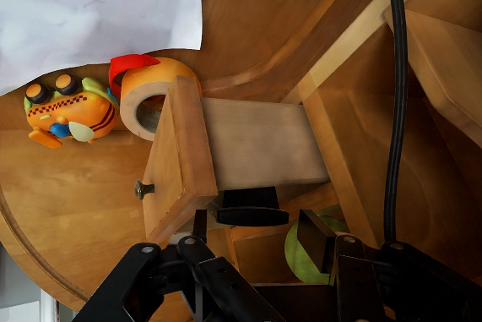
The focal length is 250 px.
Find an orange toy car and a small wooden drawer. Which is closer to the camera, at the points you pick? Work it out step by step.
Orange toy car: at (78, 118), depth ≈ 33.4 cm
Small wooden drawer: at (221, 138), depth ≈ 17.3 cm
Depths: 17.3 < 33.4
Answer: small wooden drawer
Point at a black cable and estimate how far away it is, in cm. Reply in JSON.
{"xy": [387, 228], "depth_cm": 13.4}
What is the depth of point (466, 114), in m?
0.122
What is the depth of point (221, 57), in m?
0.359
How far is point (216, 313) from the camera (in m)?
0.079
